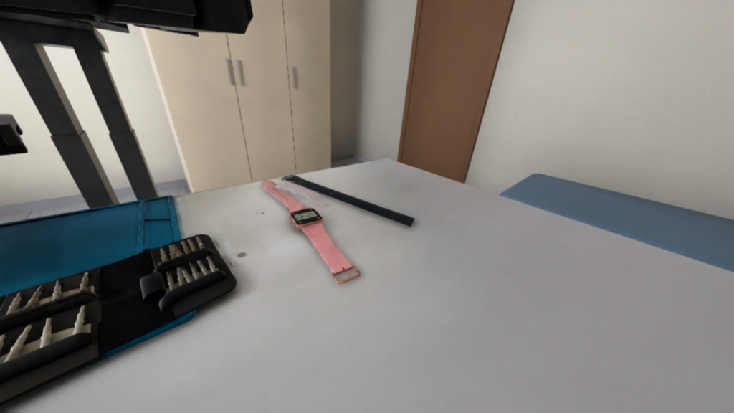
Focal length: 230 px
What's the distance to the black bit case at [142, 286] from the camera position? (in inches)
=> 6.9
what is distance of the pink digital watch at [317, 235] to the camera
(in inches)
=> 10.4
How far apart are the dark strap at [368, 205] and point [344, 198] in real space, point to point? (in inches)
=> 1.7
What is the distance between the camera and the pink watch strap at [288, 198]? (in inches)
=> 13.5
Which is further into the scene, point [344, 198] or point [614, 215]?
=> point [614, 215]
what is distance of the dark strap at [368, 205] to the camera
(in inches)
=> 13.6
Kindly provide the distance between the pink watch strap at [288, 198] and the pink digital watch at [317, 235]. (in inches)
=> 4.4
